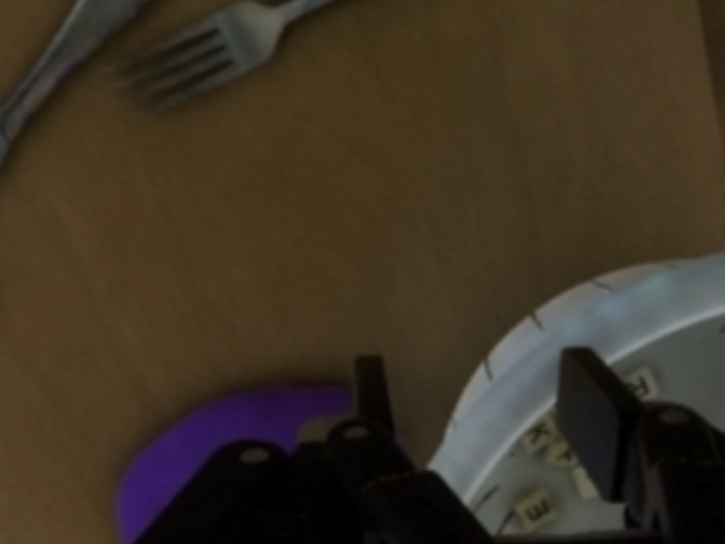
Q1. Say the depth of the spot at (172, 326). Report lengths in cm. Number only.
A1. 36.2

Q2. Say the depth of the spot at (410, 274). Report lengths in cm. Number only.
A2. 35.8

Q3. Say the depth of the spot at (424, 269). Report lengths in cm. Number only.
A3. 35.7

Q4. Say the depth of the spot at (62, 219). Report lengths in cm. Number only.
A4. 34.8

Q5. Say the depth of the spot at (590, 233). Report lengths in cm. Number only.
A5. 35.5

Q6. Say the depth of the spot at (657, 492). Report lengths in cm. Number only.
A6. 10.0

